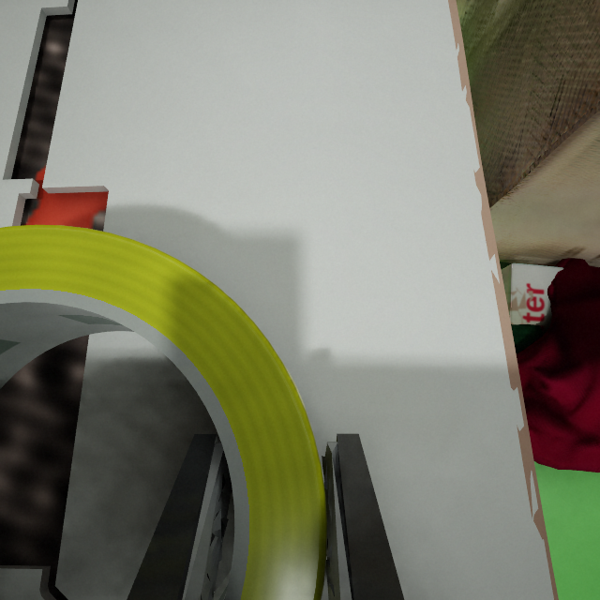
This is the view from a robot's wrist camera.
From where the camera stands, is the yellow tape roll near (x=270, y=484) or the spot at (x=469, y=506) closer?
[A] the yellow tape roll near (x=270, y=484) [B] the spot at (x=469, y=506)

A

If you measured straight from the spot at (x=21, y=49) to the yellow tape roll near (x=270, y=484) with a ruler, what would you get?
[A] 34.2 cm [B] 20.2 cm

B

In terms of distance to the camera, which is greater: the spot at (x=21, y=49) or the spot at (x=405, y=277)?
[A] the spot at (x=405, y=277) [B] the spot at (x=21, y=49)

B

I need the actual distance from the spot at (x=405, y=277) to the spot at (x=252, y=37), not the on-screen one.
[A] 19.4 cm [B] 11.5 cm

B

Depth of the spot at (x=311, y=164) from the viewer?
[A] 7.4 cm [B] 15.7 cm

B

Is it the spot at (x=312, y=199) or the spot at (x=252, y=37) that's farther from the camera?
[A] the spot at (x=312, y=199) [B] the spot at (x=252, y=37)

B

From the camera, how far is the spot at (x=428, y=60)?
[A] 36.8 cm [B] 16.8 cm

B

